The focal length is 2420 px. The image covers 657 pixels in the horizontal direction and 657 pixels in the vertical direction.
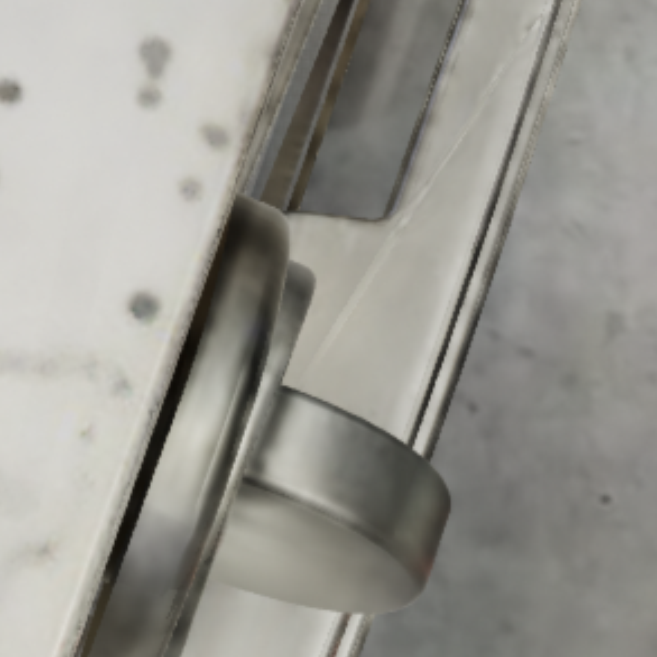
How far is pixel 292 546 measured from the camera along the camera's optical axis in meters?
0.24

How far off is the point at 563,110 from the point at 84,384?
68.8cm

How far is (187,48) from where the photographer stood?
0.21 meters

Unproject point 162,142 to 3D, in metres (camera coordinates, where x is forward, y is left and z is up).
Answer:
(0.206, 0.014, 0.016)

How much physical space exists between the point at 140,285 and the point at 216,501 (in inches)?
1.23

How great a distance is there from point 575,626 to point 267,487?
580mm

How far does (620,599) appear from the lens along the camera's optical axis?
0.80 metres

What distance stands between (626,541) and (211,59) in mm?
620

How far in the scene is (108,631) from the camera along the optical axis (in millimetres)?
228

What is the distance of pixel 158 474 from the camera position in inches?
8.79

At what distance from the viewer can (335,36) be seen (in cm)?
53.8

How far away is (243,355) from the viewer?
227 millimetres

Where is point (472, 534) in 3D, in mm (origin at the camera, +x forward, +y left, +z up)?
(804, -48, -69)

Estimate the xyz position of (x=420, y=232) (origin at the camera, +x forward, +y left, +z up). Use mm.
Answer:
(352, -13, 14)

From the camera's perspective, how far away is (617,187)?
863 mm

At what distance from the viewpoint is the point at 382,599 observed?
0.25 meters

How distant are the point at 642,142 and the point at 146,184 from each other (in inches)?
26.84
